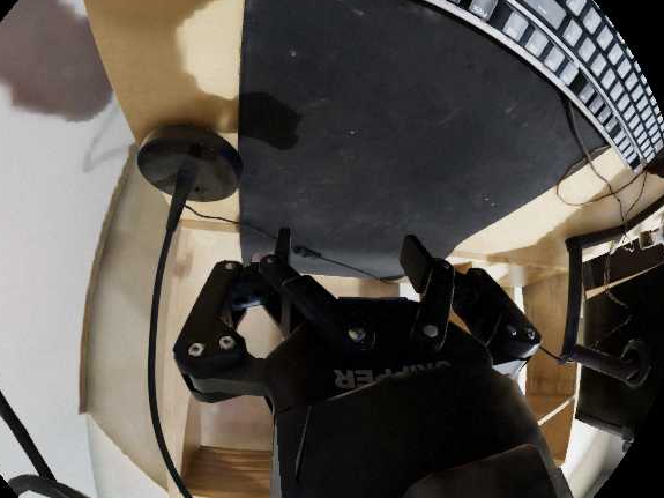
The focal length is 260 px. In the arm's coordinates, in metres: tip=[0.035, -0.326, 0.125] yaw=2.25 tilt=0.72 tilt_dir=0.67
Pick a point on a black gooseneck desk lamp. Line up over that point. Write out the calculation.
Black gooseneck desk lamp: at (210, 175)
Spot straight below the gripper: (341, 124)
Error right in the picture ≈ -0.127 m
Error up in the picture ≈ -0.057 m
Picture right, in the arm's axes = (cos(yaw), sin(yaw)) = (cos(2.25), sin(2.25)) = (-0.628, 0.778)
Picture up, in the arm's axes = (-sin(yaw), cos(yaw)) = (-0.778, -0.628)
Move = error right × picture right + error up × picture up = -0.127 × (-0.628, 0.778) + (-0.057) × (-0.778, -0.628) = (0.124, -0.063) m
New position = tip + move = (0.035, -0.326) + (0.124, -0.063) = (0.159, -0.389) m
Distance to move = √(0.124² + (-0.063)²) = 0.139 m
Already lined up (within 0.02 m)? 0.139 ≥ 0.02, so no
